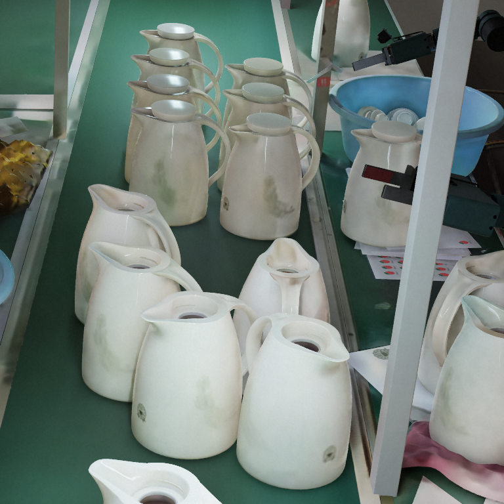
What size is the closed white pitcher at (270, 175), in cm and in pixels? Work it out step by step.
Actual size ≈ 19.8 cm
Edge pixels: (264, 240), (274, 134)
Size in the image = √((274 - 264)² + (240 - 134)²) = 106 px
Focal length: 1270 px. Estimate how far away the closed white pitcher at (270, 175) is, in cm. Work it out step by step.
Depth = focal length × actual size / size in the image = 1270 × 19.8 / 106 = 237.2 cm
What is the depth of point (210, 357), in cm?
165.5
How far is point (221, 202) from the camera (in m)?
2.377
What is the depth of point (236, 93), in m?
2.491
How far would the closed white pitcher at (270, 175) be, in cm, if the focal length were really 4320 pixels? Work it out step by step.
Depth = focal length × actual size / size in the image = 4320 × 19.8 / 106 = 806.9 cm
